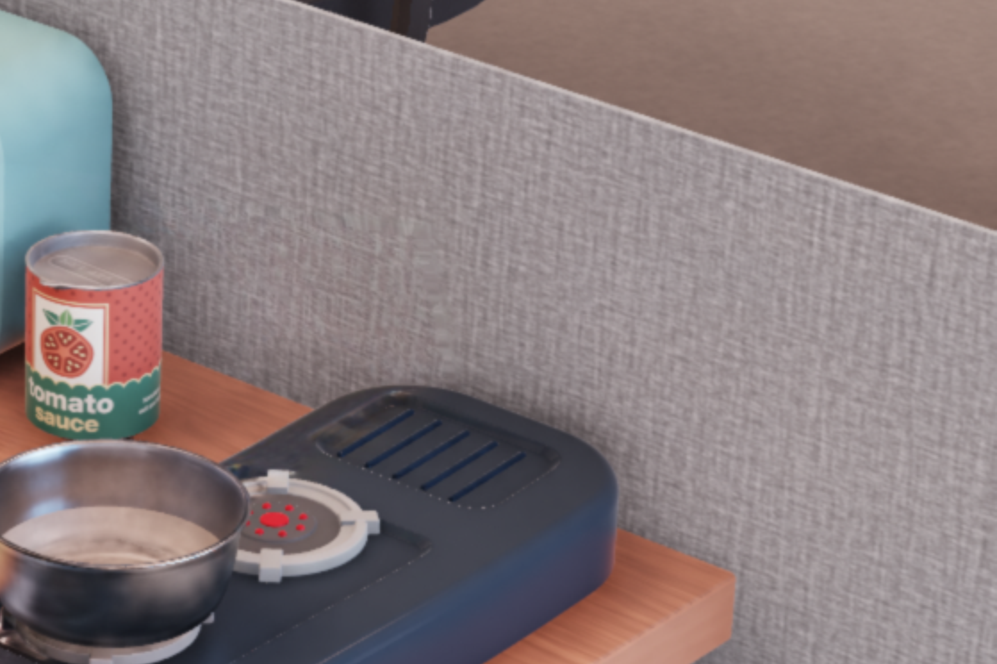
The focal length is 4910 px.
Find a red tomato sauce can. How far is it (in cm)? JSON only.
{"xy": [86, 338], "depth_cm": 231.5}
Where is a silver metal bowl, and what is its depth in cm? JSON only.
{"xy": [68, 548], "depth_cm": 213.3}
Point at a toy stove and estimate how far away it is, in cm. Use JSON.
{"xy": [379, 482], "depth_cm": 220.8}
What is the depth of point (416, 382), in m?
2.34
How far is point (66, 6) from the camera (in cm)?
241.0
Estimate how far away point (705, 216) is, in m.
2.19
